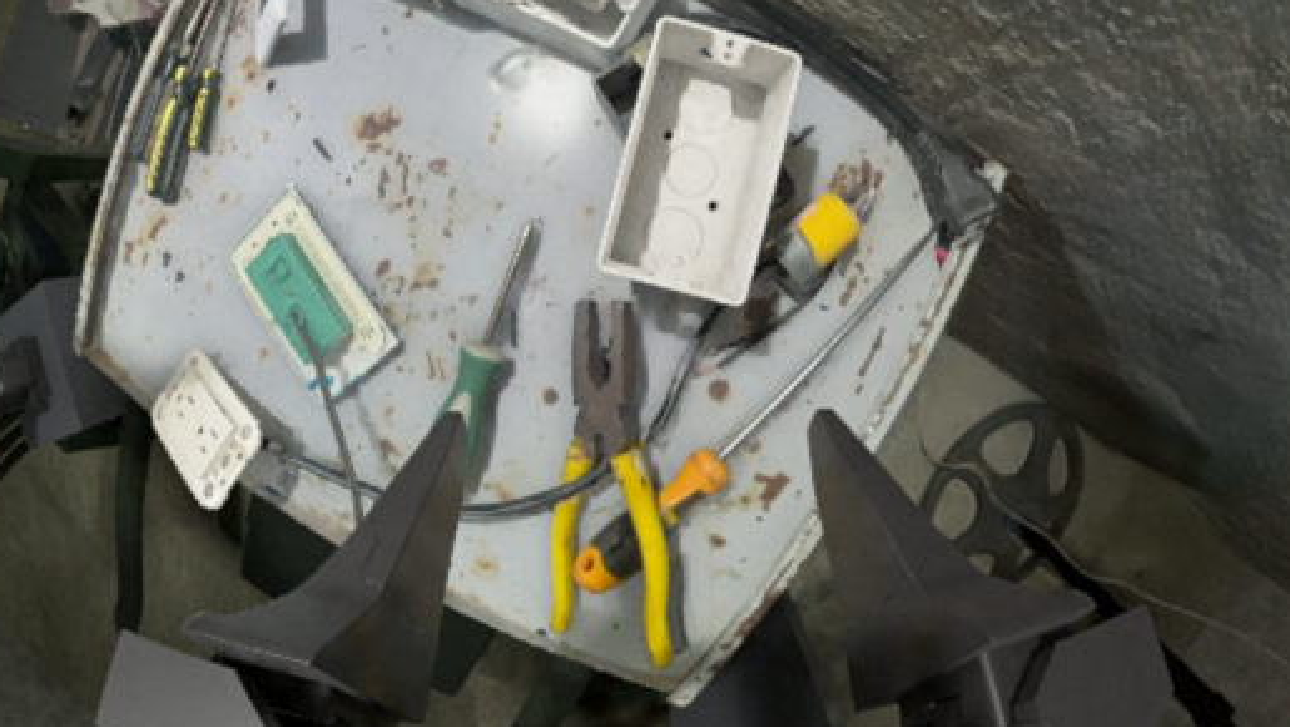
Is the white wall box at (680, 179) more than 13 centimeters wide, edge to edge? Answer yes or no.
No
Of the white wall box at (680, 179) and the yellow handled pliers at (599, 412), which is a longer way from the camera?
The yellow handled pliers
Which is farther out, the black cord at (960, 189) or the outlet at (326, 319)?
The outlet
